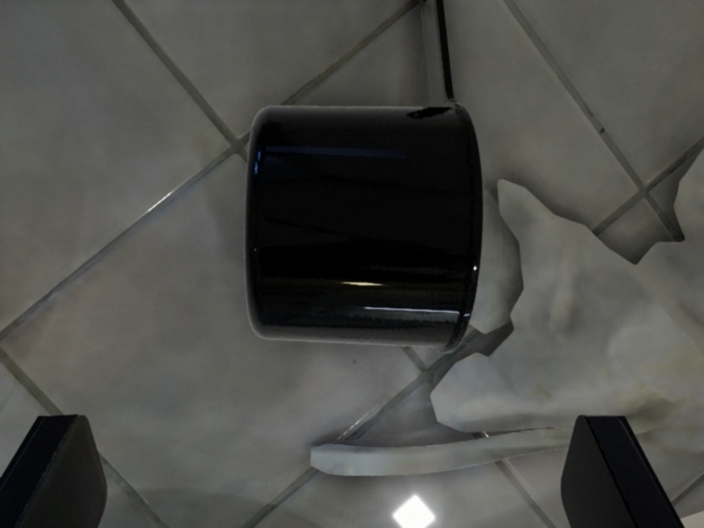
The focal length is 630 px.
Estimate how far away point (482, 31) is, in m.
0.234
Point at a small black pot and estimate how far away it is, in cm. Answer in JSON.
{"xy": [320, 253], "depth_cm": 16.0}
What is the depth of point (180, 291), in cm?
22.7
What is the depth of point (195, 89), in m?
0.223
